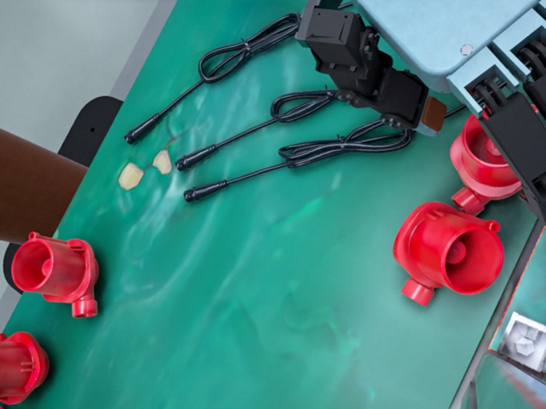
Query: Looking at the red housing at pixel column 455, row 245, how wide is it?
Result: About 6.7 centimeters
